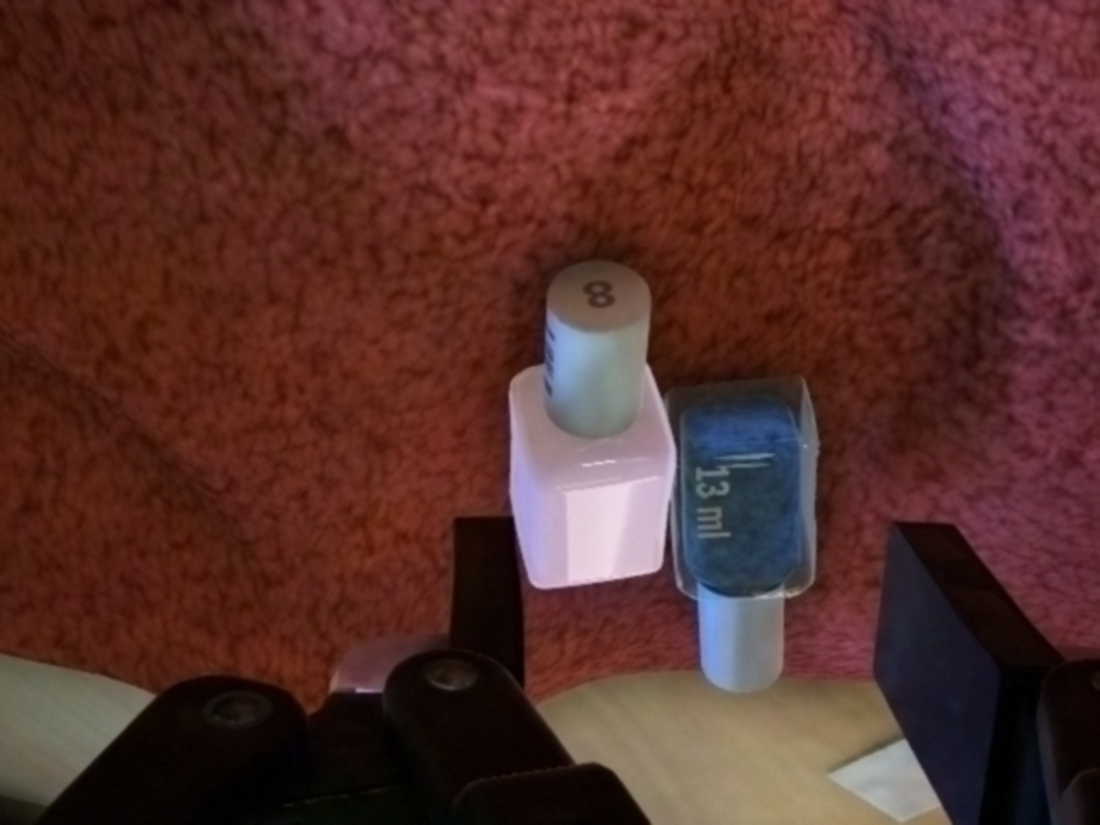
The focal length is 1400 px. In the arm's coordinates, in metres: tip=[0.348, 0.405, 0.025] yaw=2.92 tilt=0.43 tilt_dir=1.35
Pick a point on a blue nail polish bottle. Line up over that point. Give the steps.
Blue nail polish bottle: at (729, 552)
Spot straight below the gripper: (642, 213)
Offset right in the image: about 0.023 m
Offset up in the image: about -0.072 m
Image right, in the arm's axes = (cos(yaw), sin(yaw)) = (cos(2.92), sin(2.92)) = (-0.976, 0.220)
Image up, in the arm's axes = (-sin(yaw), cos(yaw)) = (-0.220, -0.976)
Move = offset right * image right + offset up * image up = 0.023 * (-0.976, 0.220) + (-0.072) * (-0.220, -0.976) = (-0.007, 0.075) m
Goal = tip + move = (0.348, 0.405) + (-0.007, 0.075) = (0.341, 0.480) m
Length of the move = sqrt((-0.007)^2 + 0.075^2) = 0.075 m
Lined up already (within 0.02 m)? 0.075 >= 0.02, so no
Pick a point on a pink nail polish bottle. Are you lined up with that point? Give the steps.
Pink nail polish bottle: at (593, 531)
Spot straight below the gripper: (642, 213)
Offset right in the image: about -0.003 m
Offset up in the image: about -0.062 m
Image right, in the arm's axes = (cos(yaw), sin(yaw)) = (cos(2.92), sin(2.92)) = (-0.976, 0.220)
Image up, in the arm's axes = (-sin(yaw), cos(yaw)) = (-0.220, -0.976)
Move = offset right * image right + offset up * image up = -0.003 * (-0.976, 0.220) + (-0.062) * (-0.220, -0.976) = (0.017, 0.060) m
Goal = tip + move = (0.348, 0.405) + (0.017, 0.060) = (0.365, 0.465) m
Length of the move = sqrt(0.017^2 + 0.060^2) = 0.062 m
Lined up (within 0.02 m)? 0.062 >= 0.02, so no
